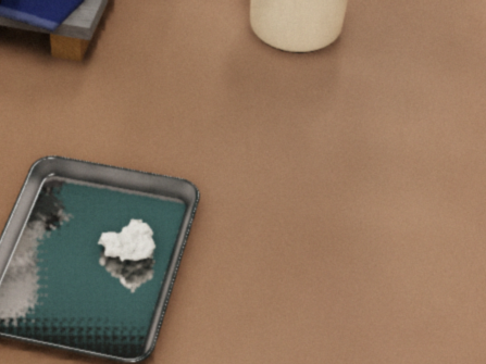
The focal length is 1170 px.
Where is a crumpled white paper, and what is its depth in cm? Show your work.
Position in the image: (137, 248)
Edges: (104, 254), (153, 232)
Apparent span = √((153 − 104)² + (254 − 232)²) = 54 px
Actual span ≈ 6.0 cm
Depth = focal length × actual span / apparent span = 1170 × 6.0 / 54 = 130.0 cm
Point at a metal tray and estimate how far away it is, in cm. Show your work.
Position in the image: (55, 217)
Edges: (2, 232), (173, 283)
Apparent span = √((173 − 2)² + (283 − 232)²) = 178 px
Actual span ≈ 20.3 cm
Depth = focal length × actual span / apparent span = 1170 × 20.3 / 178 = 133.4 cm
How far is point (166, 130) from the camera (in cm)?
144.1
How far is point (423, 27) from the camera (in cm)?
157.1
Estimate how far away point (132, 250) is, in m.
1.275
